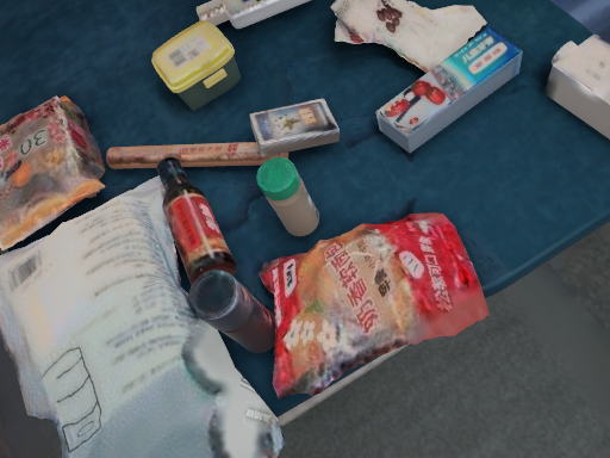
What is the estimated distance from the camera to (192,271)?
55.2 centimetres

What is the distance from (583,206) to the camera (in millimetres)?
530

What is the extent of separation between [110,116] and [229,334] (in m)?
0.401

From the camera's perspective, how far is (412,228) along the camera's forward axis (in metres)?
0.539

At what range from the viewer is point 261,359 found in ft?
1.784

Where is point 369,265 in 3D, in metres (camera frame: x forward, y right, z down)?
(0.503, 0.060, 0.033)

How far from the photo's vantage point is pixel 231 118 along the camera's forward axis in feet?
2.237

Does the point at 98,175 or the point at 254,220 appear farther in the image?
the point at 98,175

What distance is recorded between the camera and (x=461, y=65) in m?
0.589

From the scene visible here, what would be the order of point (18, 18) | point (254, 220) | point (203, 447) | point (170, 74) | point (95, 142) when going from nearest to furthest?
point (203, 447) < point (254, 220) < point (170, 74) < point (95, 142) < point (18, 18)

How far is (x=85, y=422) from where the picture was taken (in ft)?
1.644

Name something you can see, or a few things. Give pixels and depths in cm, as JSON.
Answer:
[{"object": "small card pack", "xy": [266, 128], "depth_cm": 60.6}, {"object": "dark sauce bottle", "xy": [200, 247], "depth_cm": 55.7}, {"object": "long rectangular box", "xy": [489, 62], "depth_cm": 58.2}, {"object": "red food bag", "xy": [358, 291], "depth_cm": 49.8}]

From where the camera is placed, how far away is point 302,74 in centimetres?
68.4

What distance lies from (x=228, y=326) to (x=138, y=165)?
0.296 meters

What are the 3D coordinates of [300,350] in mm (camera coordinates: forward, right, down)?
(497, -4, 110)

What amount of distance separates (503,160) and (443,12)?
0.203m

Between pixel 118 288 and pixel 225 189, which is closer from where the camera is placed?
pixel 118 288

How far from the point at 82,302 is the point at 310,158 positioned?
0.288m
